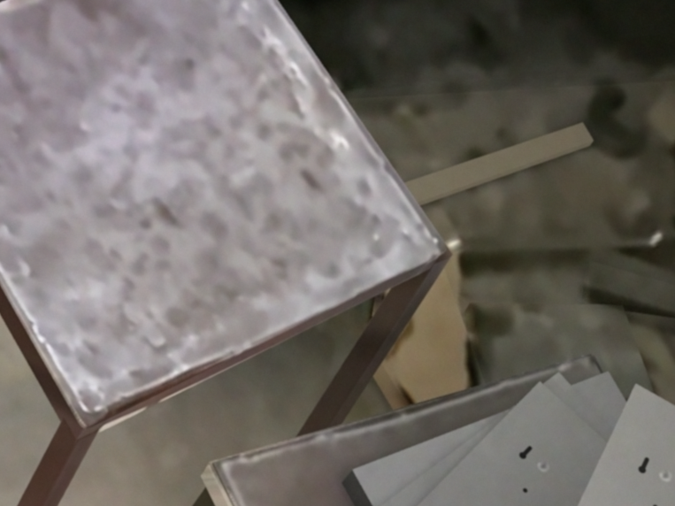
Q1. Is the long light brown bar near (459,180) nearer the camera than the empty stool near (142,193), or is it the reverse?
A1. The empty stool is closer to the camera.

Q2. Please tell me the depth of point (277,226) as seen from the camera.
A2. That's 331 centimetres.

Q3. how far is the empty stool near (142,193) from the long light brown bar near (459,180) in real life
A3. About 94 centimetres.

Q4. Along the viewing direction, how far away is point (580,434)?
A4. Point (580,434) sits about 327 centimetres away.

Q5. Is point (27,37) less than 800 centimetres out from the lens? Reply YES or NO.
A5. YES.

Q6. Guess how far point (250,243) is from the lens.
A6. Somewhere near 329 centimetres.

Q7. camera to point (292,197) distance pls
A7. Somewhere near 333 centimetres.

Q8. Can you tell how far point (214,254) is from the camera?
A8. It's roughly 327 centimetres from the lens.

